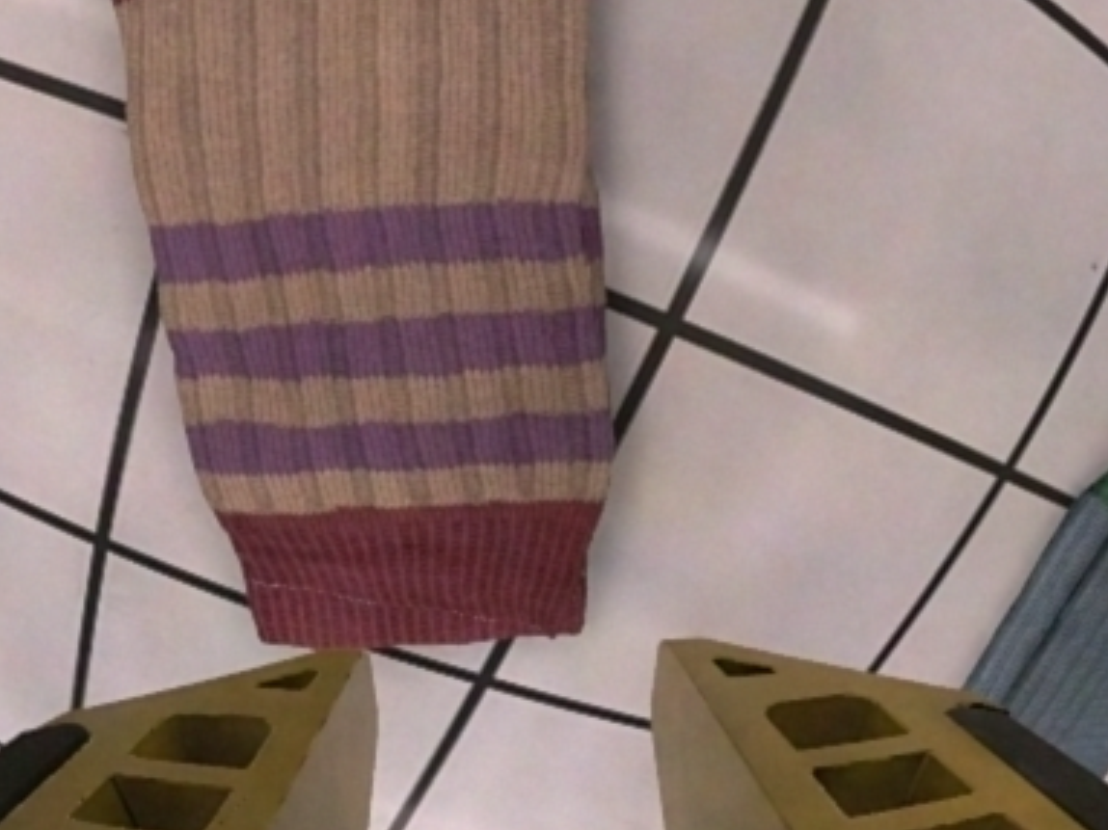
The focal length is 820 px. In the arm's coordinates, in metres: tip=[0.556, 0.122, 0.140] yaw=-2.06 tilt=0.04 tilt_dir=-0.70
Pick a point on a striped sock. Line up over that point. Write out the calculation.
Striped sock: at (279, 91)
Spot straight below the gripper: (501, 427)
Offset right in the picture ≈ -0.038 m
Offset up in the picture ≈ 0.065 m
Picture right, in the arm's axes = (cos(yaw), sin(yaw)) = (cos(-2.06), sin(-2.06)) = (-0.470, -0.883)
Picture up, in the arm's axes = (-sin(yaw), cos(yaw)) = (0.883, -0.470)
Move = offset right · picture right + offset up · picture up = -0.038 · (-0.470, -0.883) + 0.065 · (0.883, -0.470) = (0.075, 0.003) m
Goal = tip + move = (0.556, 0.122) + (0.075, 0.003) = (0.631, 0.125) m
Length of the move = √(0.075² + 0.003²) = 0.075 m
Lined up already (within 0.02 m)? 0.075 ≥ 0.02, so no
